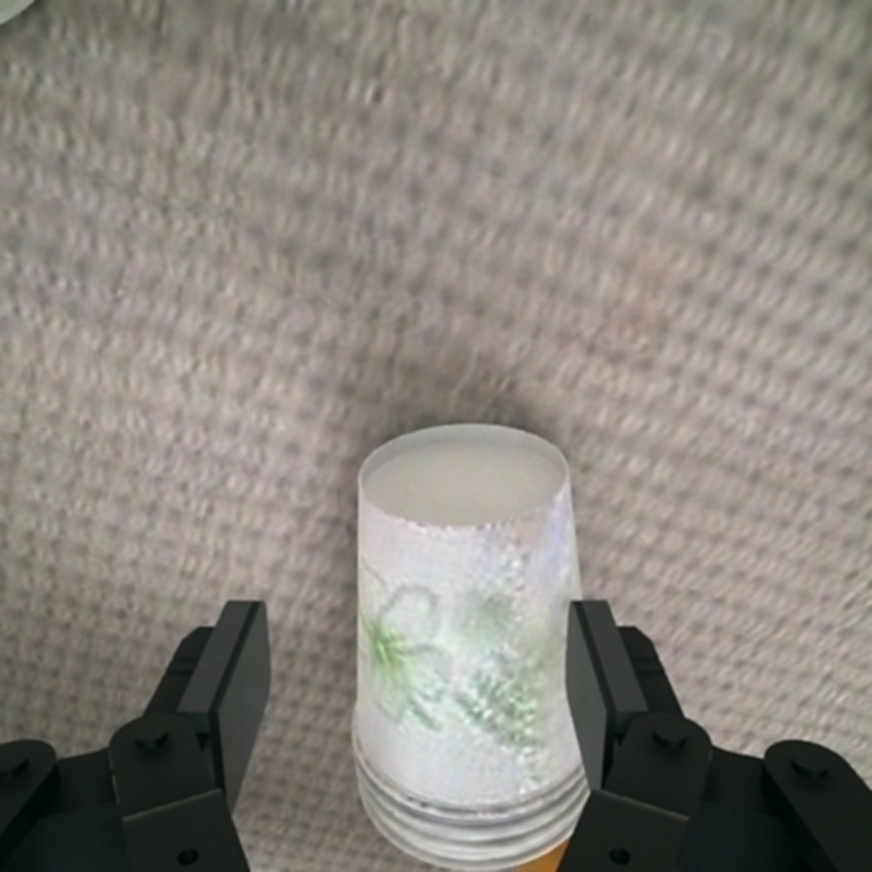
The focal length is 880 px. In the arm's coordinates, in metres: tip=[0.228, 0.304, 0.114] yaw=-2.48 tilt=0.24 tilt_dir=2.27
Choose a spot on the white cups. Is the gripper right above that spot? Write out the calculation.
White cups: at (448, 630)
Going straight down, the gripper lands at: (418, 543)
Gap right in the picture ≈ 0.007 m
Gap up in the picture ≈ -0.021 m
Picture right, in the arm's axes = (cos(yaw), sin(yaw)) = (cos(-2.48), sin(-2.48)) = (-0.789, -0.614)
Picture up, in the arm's axes = (-sin(yaw), cos(yaw)) = (0.614, -0.789)
Move = gap right * picture right + gap up * picture up = 0.007 * (-0.789, -0.614) + (-0.021) * (0.614, -0.789) = (-0.018, 0.012) m
New position = tip + move = (0.228, 0.304) + (-0.018, 0.012) = (0.210, 0.316) m
Length of the move = sqrt((-0.018)^2 + 0.012^2) = 0.022 m
Lined up (within 0.02 m)? 0.022 >= 0.02, so no
